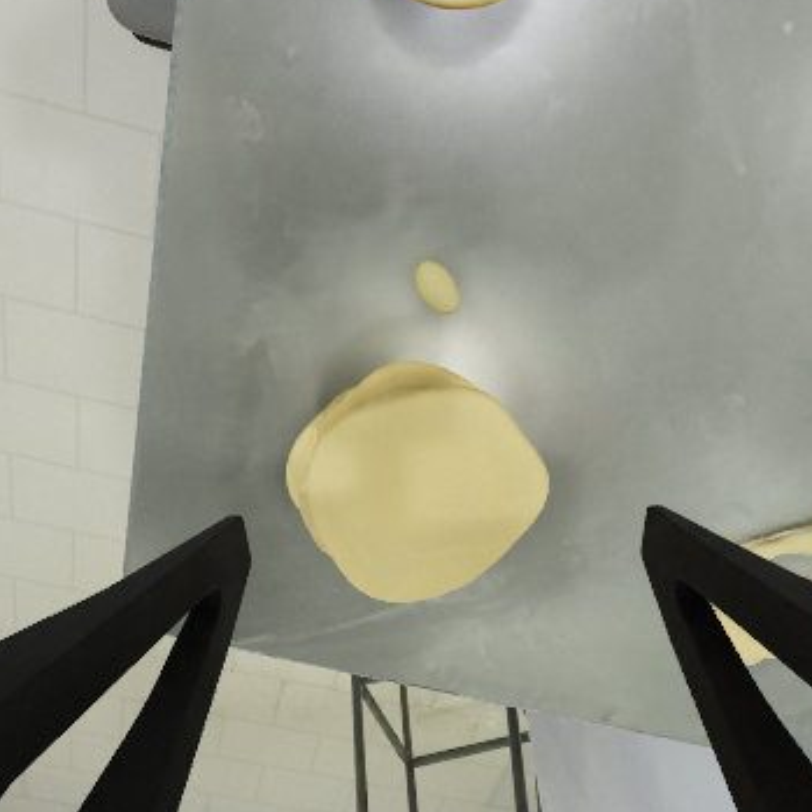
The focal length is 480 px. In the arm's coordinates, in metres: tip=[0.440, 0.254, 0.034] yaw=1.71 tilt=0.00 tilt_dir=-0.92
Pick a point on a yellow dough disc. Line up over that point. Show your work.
Yellow dough disc: pixel (426, 503)
Going straight down, the gripper lands at: (440, 434)
Gap right in the picture: about -0.006 m
Gap up in the picture: about -0.025 m
Picture right, in the arm's axes = (cos(yaw), sin(yaw)) = (cos(1.71), sin(1.71)) = (-0.139, 0.990)
Picture up, in the arm's axes = (-sin(yaw), cos(yaw)) = (-0.990, -0.139)
Move = gap right * picture right + gap up * picture up = -0.006 * (-0.139, 0.990) + (-0.025) * (-0.990, -0.139) = (0.026, -0.002) m
New position = tip + move = (0.440, 0.254) + (0.026, -0.002) = (0.466, 0.252) m
Length of the move = sqrt(0.026^2 + (-0.002)^2) = 0.026 m
Already lined up (within 0.02 m)? 0.026 >= 0.02, so no
